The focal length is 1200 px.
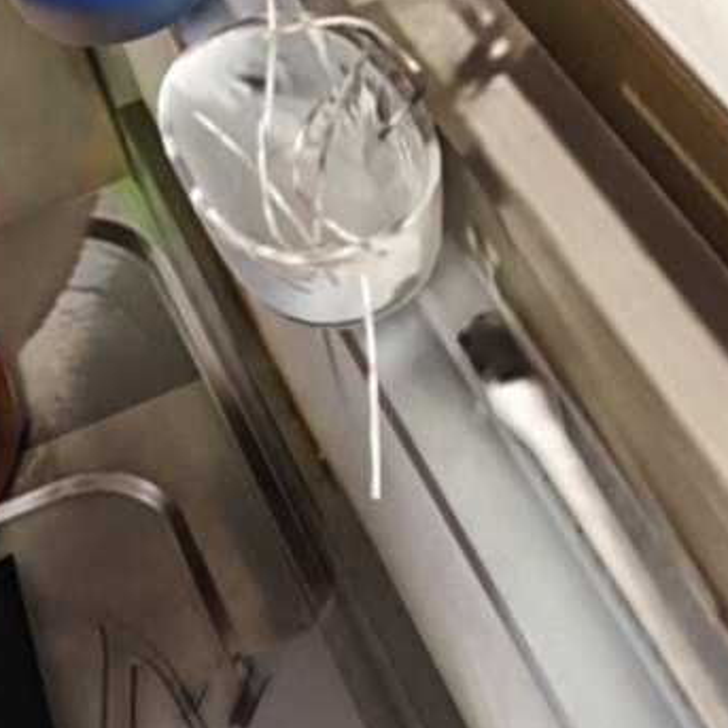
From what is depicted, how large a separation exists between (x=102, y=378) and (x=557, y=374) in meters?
0.374

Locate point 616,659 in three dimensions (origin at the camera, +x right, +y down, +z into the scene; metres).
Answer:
(0.054, 0.063, 0.252)

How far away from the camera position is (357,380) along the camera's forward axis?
341 mm

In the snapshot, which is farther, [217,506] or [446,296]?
[217,506]

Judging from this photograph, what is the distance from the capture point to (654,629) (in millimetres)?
248

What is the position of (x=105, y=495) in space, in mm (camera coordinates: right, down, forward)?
(-121, 62, 580)

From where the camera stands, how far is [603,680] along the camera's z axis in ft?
0.820

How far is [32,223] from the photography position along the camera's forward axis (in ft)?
2.270

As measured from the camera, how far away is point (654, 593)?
0.828 feet

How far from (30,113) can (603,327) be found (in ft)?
1.534

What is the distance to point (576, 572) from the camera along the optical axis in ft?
0.873

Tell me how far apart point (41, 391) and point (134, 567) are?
116mm

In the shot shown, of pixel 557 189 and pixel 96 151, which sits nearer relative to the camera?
pixel 557 189

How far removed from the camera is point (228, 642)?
0.524m

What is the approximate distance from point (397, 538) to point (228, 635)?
0.511 ft

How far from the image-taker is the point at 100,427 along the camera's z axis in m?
0.601

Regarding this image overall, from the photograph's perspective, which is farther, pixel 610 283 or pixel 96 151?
pixel 96 151
